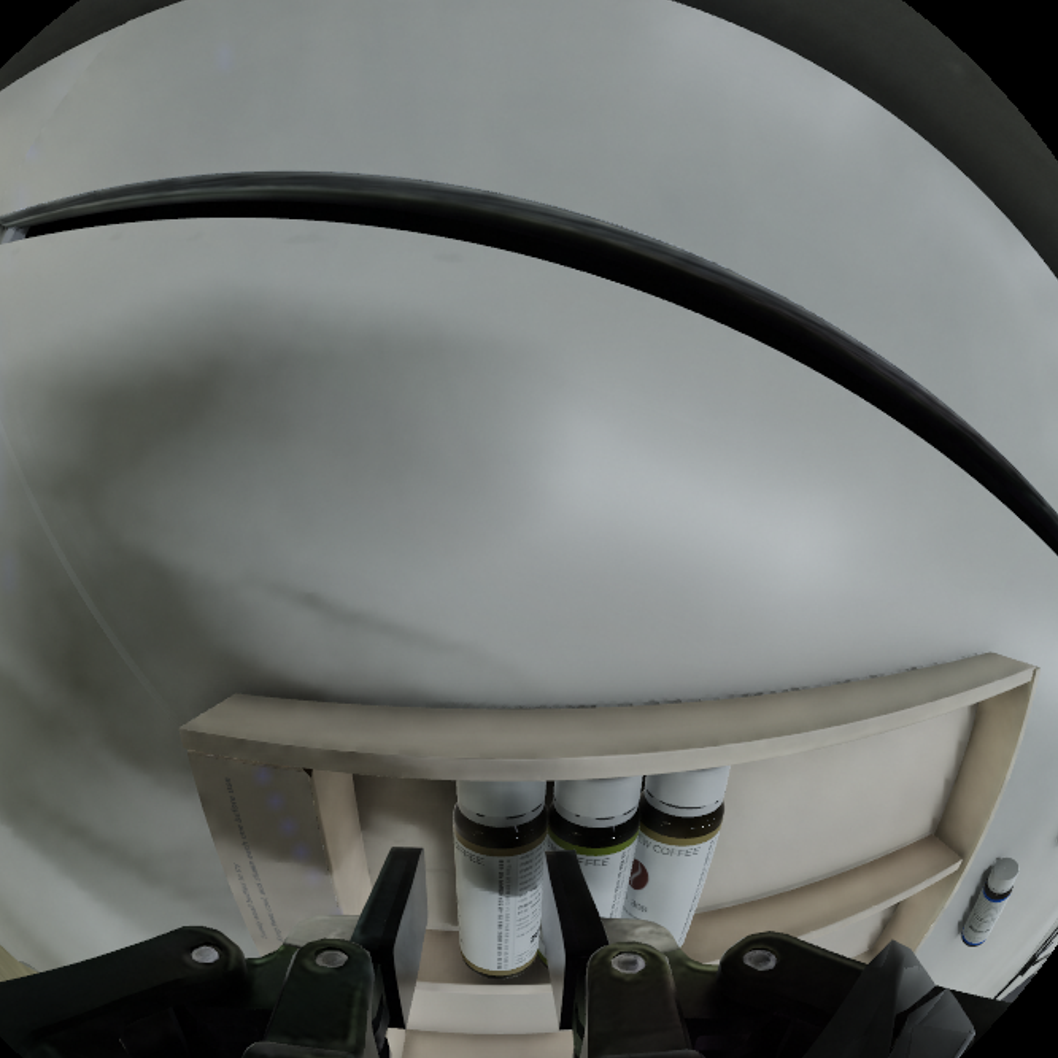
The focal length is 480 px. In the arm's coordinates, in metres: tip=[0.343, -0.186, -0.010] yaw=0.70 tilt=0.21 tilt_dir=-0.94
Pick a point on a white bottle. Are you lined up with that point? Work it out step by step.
White bottle: pixel (513, 893)
Going straight down, the gripper lands at: (484, 867)
Gap right in the picture ≈ 0.007 m
Gap up in the picture ≈ -0.010 m
Picture right, in the arm's axes = (cos(yaw), sin(yaw)) = (cos(0.70), sin(0.70)) = (0.765, 0.644)
Picture up, in the arm's axes = (-sin(yaw), cos(yaw)) = (-0.644, 0.765)
Move = gap right * picture right + gap up * picture up = 0.007 * (0.765, 0.644) + (-0.010) * (-0.644, 0.765) = (0.012, -0.003) m
Goal = tip + move = (0.343, -0.186) + (0.012, -0.003) = (0.355, -0.189) m
Length of the move = sqrt(0.012^2 + (-0.003)^2) = 0.012 m
Lined up (within 0.02 m)? 0.012 < 0.02, so yes
